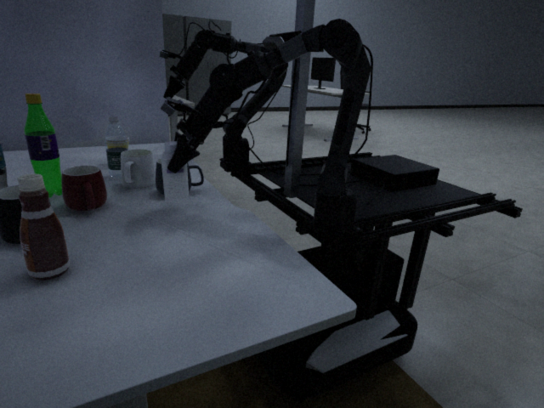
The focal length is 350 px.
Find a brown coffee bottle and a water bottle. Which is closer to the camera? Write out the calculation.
Brown coffee bottle: pixel (34, 234), depth ≈ 52.6 cm
Water bottle: pixel (112, 142), depth ≈ 99.0 cm
Compare the depths: 52.6 < 99.0
Closer to the camera: brown coffee bottle
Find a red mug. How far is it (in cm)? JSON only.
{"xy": [82, 186], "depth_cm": 78.2}
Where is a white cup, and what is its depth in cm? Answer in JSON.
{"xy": [133, 166], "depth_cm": 94.2}
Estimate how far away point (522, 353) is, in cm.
150.2
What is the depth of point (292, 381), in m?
1.145
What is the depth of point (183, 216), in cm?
81.3
